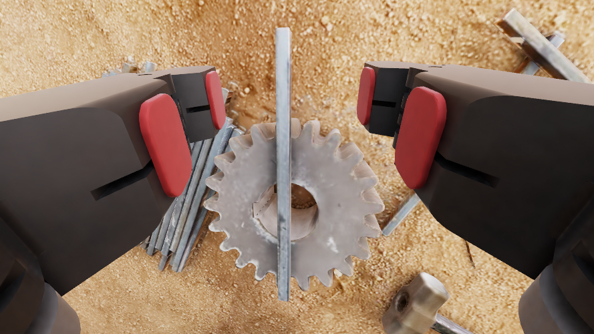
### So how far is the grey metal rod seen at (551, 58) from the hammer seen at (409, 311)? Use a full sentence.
Taking depth into account, the grey metal rod seen at (551, 58) and the hammer seen at (409, 311) are 28.9 cm apart.

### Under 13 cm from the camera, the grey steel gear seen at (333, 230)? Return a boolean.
False

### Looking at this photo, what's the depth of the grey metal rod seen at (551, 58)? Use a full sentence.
The depth at the grey metal rod seen at (551, 58) is 19.7 cm.

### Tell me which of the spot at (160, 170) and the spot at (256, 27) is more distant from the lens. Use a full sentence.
Looking at the spot at (160, 170) and the spot at (256, 27), the one further back is the spot at (256, 27).

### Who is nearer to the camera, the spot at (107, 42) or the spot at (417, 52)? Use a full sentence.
Between the spot at (107, 42) and the spot at (417, 52), the one closer to the camera is the spot at (417, 52).

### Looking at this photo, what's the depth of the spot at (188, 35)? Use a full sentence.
The depth at the spot at (188, 35) is 27.1 cm.

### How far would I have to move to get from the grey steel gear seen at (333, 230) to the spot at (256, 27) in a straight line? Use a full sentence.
The real-world distance between the grey steel gear seen at (333, 230) and the spot at (256, 27) is approximately 24.4 cm.

